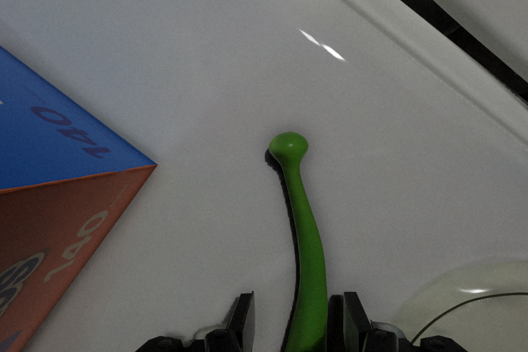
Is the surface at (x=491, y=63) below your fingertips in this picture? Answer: No.
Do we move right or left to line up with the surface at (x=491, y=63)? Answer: Right.
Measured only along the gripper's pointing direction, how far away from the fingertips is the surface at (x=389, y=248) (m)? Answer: 0.018 m.
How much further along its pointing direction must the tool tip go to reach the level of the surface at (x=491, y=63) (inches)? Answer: 7.4 in.
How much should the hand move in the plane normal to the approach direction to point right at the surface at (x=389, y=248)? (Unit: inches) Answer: 1.9 in to the right; 1.0 in up.
